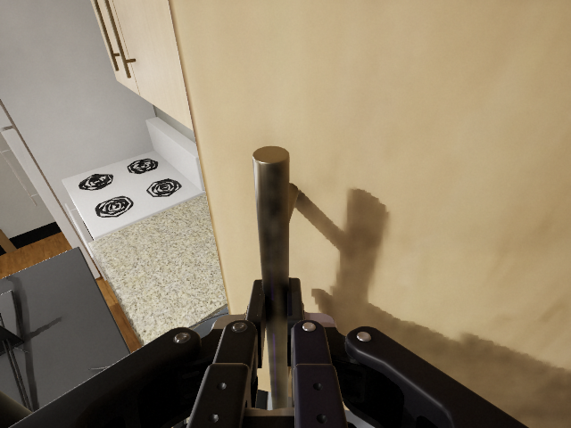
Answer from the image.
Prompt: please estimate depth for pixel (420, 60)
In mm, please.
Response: 98 mm

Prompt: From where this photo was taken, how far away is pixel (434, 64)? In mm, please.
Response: 98 mm

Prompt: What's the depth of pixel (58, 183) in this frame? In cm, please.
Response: 169.6 cm

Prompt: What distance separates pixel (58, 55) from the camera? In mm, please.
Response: 1440 mm

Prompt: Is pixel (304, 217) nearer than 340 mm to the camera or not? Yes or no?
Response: yes

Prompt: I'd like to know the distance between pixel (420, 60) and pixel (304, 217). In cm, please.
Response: 7.9 cm

